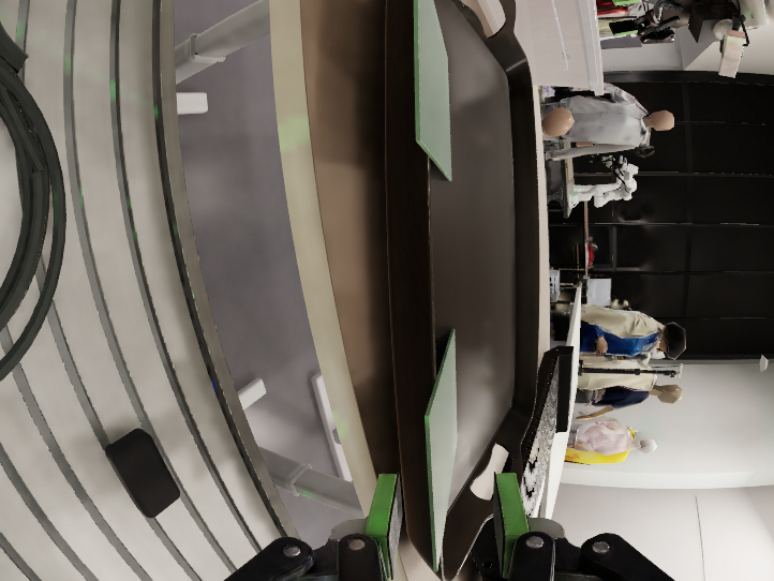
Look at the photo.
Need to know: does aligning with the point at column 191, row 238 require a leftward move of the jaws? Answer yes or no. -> Yes
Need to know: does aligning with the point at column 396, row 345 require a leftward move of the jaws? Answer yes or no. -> Yes
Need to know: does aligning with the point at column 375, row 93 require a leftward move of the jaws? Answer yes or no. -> Yes
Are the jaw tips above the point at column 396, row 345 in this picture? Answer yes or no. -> No
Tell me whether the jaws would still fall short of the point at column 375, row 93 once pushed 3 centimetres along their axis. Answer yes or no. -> Yes
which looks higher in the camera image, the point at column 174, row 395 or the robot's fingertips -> The point at column 174, row 395
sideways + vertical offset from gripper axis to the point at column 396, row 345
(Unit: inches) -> Left: 0.9 inches; up: 1.9 inches
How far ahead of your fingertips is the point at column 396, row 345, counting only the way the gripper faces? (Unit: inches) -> Around 1.8 inches
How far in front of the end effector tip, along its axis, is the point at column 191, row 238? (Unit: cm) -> Around 8.3 centimetres
